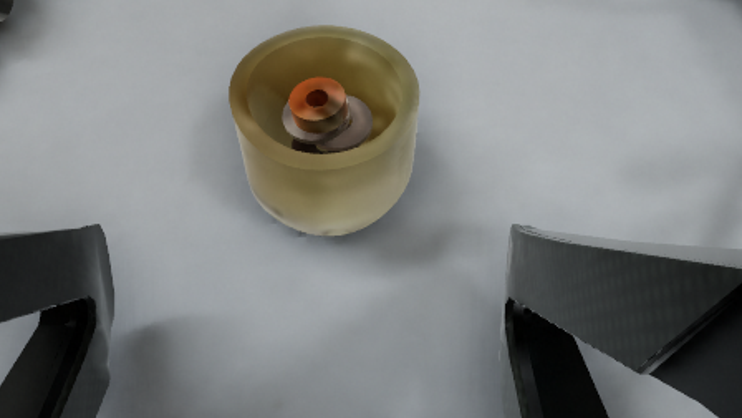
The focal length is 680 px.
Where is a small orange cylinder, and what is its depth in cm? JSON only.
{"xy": [327, 123], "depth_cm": 10.8}
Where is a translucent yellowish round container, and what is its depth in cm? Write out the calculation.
Position in the image: (376, 166)
Endpoints: (308, 26), (356, 230)
Apparent size = √((356 − 308)² + (230 − 26)²) = 210 px
True size ≈ 3.5 cm
Depth = focal length × true size ÷ apparent size = 680 × 3.5 ÷ 210 = 11.3 cm
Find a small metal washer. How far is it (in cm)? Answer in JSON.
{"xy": [292, 133], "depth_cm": 11.2}
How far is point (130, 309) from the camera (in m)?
0.108
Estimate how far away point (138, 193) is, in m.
0.120
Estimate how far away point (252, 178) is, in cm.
11.2
